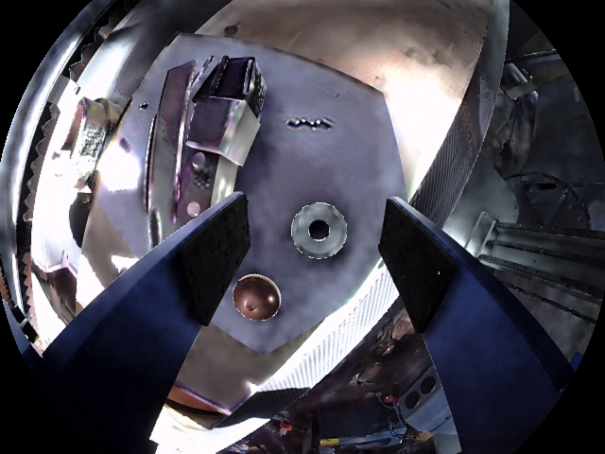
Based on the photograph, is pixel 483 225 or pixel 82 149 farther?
pixel 483 225

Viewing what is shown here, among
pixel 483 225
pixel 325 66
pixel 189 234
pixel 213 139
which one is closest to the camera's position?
pixel 189 234

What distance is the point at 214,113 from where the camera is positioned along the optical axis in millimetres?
76

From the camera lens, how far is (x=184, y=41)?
103 mm

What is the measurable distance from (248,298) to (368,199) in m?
0.08

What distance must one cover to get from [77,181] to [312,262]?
20.6 centimetres

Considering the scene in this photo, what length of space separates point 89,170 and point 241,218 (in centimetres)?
16.5

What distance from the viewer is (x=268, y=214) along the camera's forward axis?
10.8cm

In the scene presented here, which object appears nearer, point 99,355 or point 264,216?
point 99,355

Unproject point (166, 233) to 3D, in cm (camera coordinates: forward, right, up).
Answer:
(10.8, -8.0, -0.4)

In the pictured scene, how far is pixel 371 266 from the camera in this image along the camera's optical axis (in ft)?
0.34

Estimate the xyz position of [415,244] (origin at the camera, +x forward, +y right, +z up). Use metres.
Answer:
(0.057, 0.033, -0.005)

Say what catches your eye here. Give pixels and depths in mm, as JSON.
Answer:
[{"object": "grey grooved ring", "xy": [330, 216], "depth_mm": 95}, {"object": "metal strip", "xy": [163, 138], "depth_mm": 105}, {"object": "hollow cylinder", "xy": [76, 172], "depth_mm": 98}]

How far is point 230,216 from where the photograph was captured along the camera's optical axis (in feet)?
0.23

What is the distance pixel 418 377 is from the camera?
79.1 centimetres

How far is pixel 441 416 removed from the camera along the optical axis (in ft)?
1.80

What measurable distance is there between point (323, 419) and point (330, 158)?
1.43 meters

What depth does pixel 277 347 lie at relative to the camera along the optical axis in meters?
0.11
